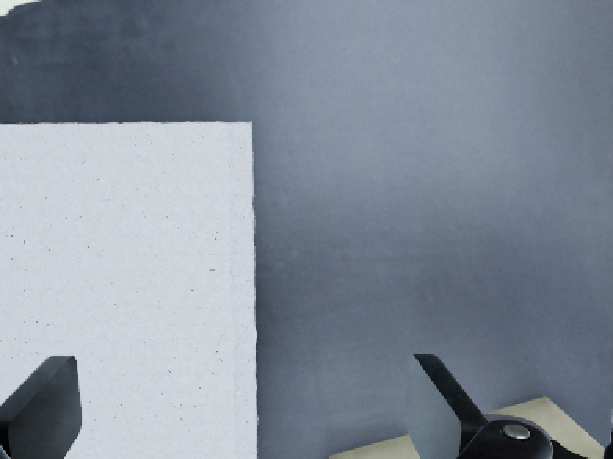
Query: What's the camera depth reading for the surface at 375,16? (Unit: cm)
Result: approximately 28.8cm
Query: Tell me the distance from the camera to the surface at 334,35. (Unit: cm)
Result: approximately 28.8cm
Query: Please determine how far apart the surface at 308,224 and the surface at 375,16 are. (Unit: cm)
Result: approximately 11.6cm
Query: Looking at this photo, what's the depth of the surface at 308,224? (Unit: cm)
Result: approximately 30.2cm
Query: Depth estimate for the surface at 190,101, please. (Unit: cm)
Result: approximately 28.6cm
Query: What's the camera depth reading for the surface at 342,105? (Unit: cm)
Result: approximately 29.4cm
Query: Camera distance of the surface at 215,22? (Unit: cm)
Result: approximately 28.2cm
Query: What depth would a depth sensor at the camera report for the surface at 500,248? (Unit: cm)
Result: approximately 31.4cm
